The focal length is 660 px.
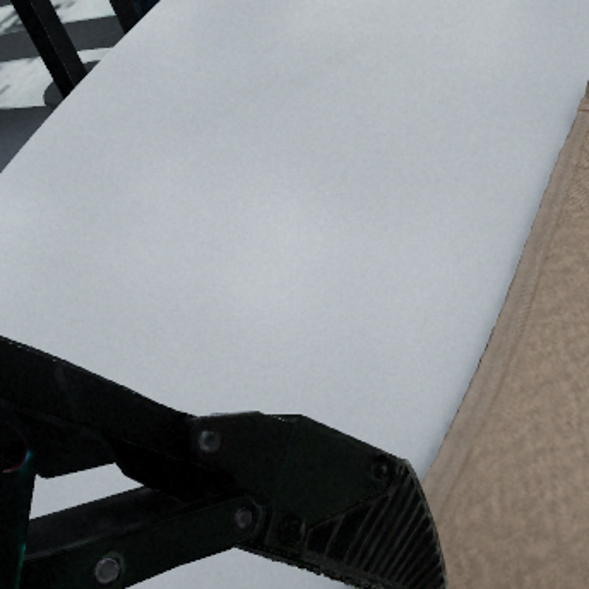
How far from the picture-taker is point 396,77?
0.46 m

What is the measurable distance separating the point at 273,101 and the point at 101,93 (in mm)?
164

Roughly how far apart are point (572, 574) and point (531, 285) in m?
0.14

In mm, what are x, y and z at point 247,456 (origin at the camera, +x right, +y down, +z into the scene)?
(-8, 27, 106)

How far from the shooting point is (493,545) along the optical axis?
23.0 centimetres

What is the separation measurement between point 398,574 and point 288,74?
42.3 centimetres

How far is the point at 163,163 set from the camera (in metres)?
0.44

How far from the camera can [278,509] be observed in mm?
109

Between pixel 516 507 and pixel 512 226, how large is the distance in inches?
6.43

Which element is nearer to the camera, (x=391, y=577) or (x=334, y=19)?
(x=391, y=577)

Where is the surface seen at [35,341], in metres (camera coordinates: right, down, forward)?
(-0.149, 0.024, 0.357)

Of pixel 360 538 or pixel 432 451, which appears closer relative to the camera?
pixel 360 538

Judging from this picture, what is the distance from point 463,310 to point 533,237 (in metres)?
0.06

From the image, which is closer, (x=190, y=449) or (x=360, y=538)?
(x=190, y=449)

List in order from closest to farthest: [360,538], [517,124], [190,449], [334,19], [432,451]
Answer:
[190,449] → [360,538] → [432,451] → [517,124] → [334,19]

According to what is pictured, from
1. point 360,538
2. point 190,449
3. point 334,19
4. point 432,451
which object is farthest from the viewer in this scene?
point 334,19

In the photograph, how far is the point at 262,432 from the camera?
0.356 ft

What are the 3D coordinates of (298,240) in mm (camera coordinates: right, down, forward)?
(3, -30, 366)

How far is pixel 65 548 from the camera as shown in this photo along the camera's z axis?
82mm

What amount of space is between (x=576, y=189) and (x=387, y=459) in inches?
10.87

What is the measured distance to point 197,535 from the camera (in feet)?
0.32

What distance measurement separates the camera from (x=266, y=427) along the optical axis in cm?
10.9

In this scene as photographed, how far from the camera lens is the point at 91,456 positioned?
0.10 m
